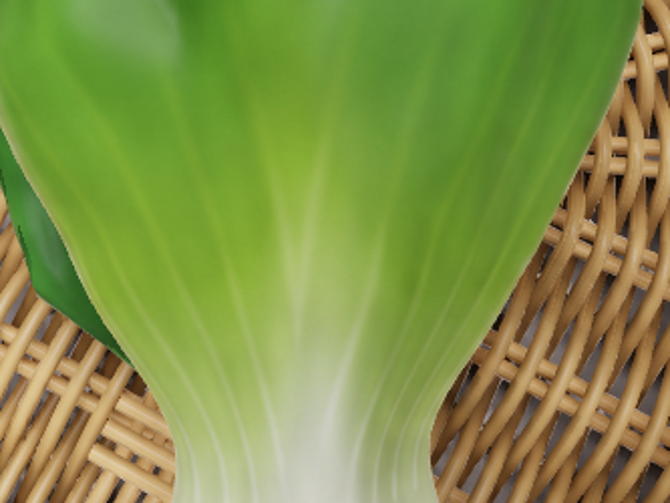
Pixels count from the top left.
Relative to the camera, the point at (192, 91) sits at a depth of 11.6 cm.
Seen from the camera, the point at (53, 497) lies at a depth of 17.4 cm.
Along the camera's viewing axis, the point at (244, 133) is 11.5 cm out.
The distance between the lens and the point at (630, 65) is 17.6 cm.
The depth at the point at (646, 403) is 18.5 cm.
